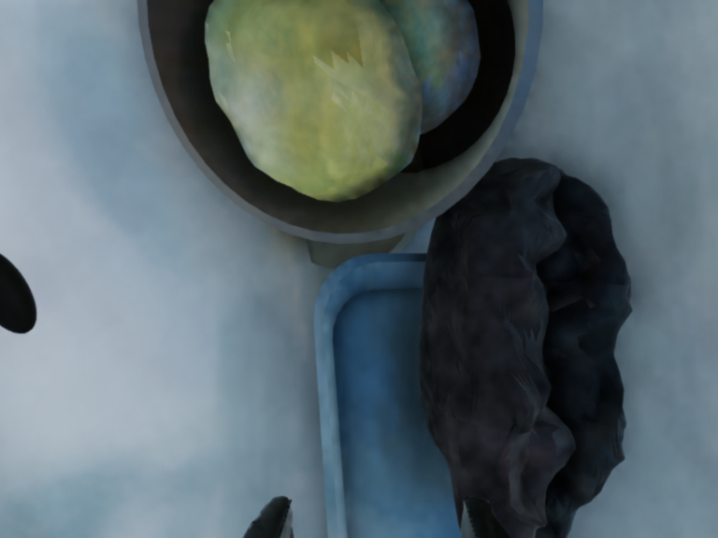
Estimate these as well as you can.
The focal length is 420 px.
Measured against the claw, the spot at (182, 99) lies left.
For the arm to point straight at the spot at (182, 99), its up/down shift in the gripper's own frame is three inches up.
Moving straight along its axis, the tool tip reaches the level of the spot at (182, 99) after two inches.
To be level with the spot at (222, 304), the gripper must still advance three inches.
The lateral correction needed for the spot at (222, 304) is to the left.
